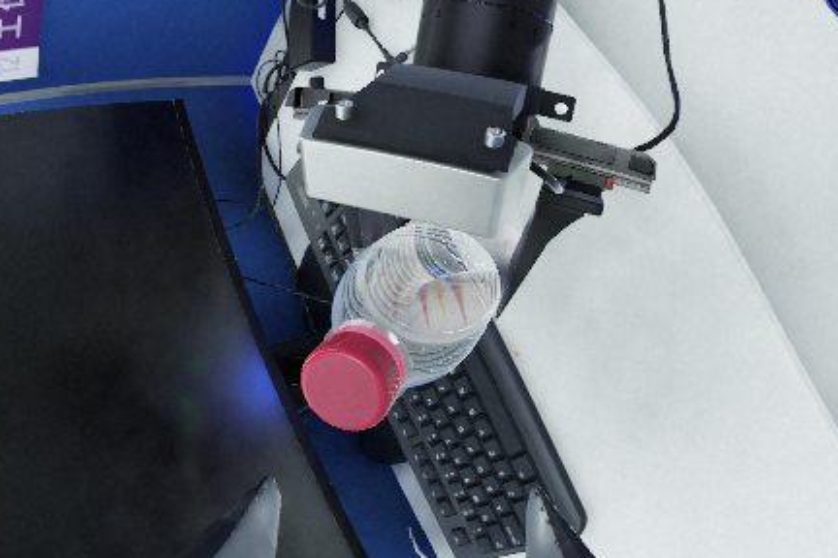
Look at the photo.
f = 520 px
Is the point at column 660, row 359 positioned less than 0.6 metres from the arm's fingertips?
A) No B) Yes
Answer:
B
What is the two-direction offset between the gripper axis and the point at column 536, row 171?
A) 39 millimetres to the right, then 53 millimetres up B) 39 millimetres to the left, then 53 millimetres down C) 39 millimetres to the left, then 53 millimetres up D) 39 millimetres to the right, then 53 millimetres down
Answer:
A
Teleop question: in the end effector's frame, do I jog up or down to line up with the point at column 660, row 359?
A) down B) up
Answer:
A
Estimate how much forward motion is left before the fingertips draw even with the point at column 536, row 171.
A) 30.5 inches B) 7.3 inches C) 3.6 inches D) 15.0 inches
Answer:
C
